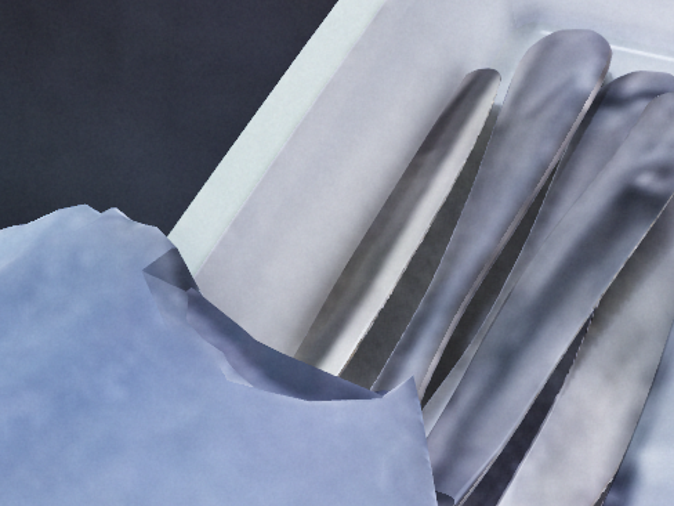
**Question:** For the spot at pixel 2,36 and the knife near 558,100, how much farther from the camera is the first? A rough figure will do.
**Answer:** Around 6 cm

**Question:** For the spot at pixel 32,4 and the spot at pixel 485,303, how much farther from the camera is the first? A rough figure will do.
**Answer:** Around 9 cm

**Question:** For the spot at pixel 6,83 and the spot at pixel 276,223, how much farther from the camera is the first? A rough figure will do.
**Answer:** Around 9 cm

